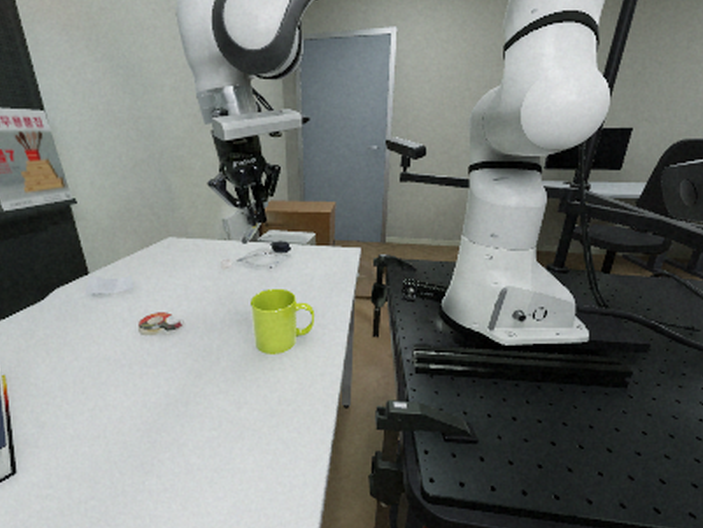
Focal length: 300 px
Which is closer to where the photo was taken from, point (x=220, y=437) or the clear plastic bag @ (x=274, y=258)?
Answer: Point (x=220, y=437), it seems.
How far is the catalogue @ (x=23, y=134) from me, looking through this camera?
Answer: I'd say 0.829 meters.
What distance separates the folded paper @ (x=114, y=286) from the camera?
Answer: Roughly 0.760 meters.
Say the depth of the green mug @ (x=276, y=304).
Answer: It's roughly 0.623 meters from the lens.
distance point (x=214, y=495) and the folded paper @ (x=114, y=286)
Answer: Roughly 0.653 meters.
